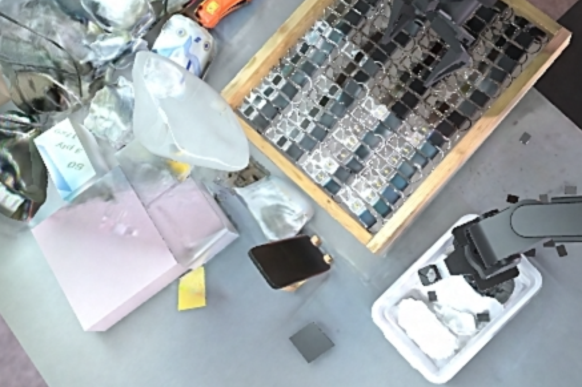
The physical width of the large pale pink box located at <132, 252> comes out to 0.199 metres.
